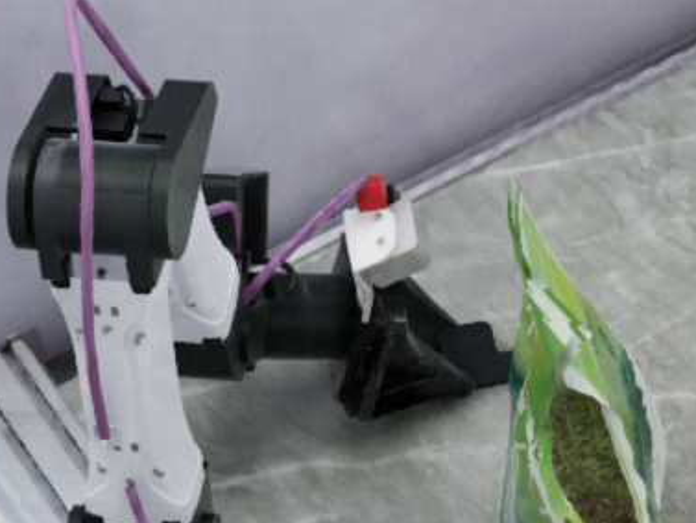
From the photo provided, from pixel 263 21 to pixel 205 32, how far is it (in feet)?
0.143

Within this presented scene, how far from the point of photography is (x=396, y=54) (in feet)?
7.704

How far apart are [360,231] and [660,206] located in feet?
0.971

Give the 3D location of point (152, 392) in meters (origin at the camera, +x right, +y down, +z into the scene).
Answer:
(-0.111, 0.074, 1.953)

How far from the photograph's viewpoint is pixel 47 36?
7.052ft

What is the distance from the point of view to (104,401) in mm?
1959

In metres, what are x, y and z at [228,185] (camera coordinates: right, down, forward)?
(-0.075, -0.047, 2.151)

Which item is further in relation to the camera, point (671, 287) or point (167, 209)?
point (671, 287)

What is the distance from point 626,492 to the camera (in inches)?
83.45

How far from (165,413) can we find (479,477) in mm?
322

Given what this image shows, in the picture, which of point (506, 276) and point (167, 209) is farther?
point (506, 276)

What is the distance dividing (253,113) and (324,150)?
8.8 centimetres

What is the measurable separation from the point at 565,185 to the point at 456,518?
0.945ft

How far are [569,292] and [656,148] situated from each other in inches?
14.29

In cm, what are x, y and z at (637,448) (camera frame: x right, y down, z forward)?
(17.3, 11.1, 205.2)

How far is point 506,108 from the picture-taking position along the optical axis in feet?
8.094

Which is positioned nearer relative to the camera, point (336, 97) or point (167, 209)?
point (167, 209)

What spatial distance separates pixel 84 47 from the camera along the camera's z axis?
217.4cm

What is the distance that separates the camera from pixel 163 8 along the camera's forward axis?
218.7 cm

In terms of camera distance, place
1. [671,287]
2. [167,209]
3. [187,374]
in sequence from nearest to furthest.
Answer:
[167,209] < [187,374] < [671,287]

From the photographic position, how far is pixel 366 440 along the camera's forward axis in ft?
7.407

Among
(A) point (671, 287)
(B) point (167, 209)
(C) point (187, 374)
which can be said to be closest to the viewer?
(B) point (167, 209)

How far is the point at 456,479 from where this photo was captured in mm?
2231
